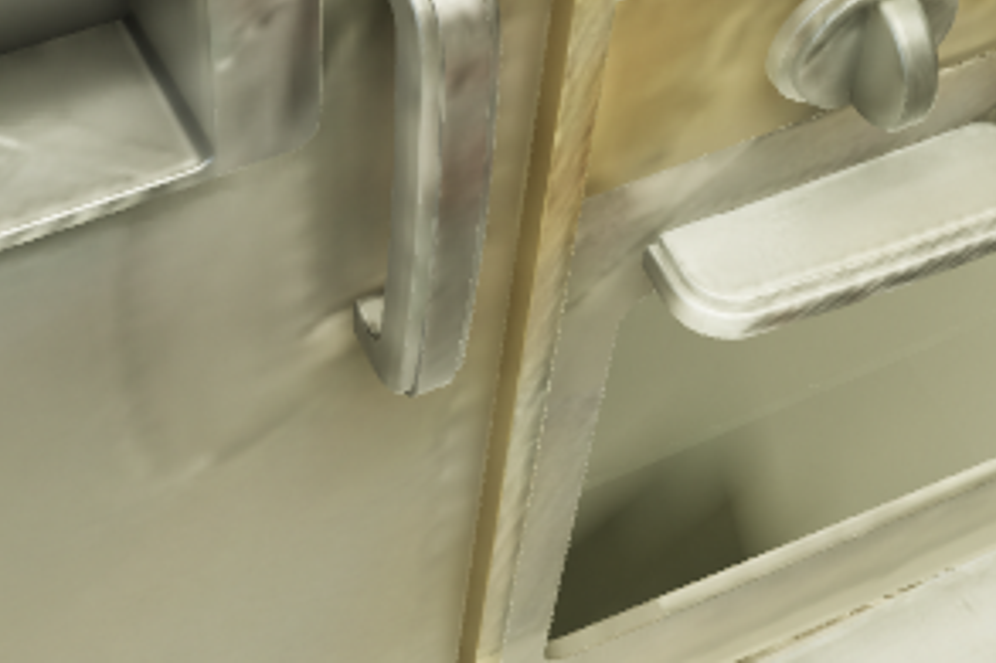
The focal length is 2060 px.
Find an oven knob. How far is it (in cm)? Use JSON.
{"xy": [875, 52], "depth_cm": 52.8}
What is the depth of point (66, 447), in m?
0.526
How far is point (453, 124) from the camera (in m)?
0.435
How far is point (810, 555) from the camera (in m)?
0.875
